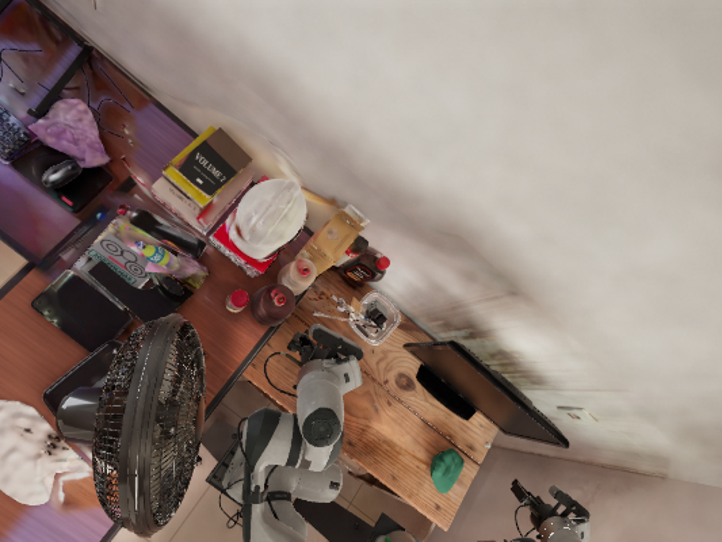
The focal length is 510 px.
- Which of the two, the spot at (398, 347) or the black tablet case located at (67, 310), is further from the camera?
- the spot at (398, 347)
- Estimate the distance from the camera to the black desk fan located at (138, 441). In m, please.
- 0.94 metres
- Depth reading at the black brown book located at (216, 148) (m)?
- 1.67 metres
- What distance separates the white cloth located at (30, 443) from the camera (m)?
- 1.43 metres
